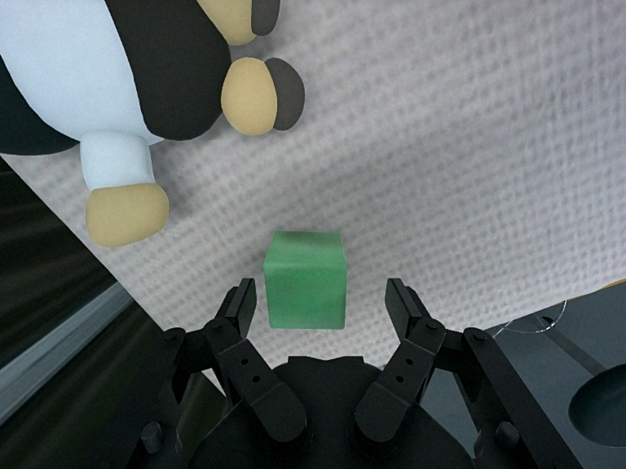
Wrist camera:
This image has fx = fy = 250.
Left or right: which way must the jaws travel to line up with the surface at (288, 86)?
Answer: Left.
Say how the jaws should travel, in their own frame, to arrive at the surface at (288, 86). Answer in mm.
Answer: It's 18 millimetres left, 116 millimetres up and 8 millimetres forward.
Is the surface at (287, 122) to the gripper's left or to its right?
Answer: Left.
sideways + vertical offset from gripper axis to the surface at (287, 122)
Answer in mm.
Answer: It's 19 millimetres left and 99 millimetres up.
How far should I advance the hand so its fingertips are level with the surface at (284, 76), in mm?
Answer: About 9 millimetres.
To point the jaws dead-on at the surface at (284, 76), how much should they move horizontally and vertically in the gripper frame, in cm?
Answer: In the tool frame, pointing the fingers straight at the surface at (284, 76) calls for a shift of 2 centimetres left and 12 centimetres up.
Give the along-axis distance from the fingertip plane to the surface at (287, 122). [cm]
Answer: About 1 centimetre.
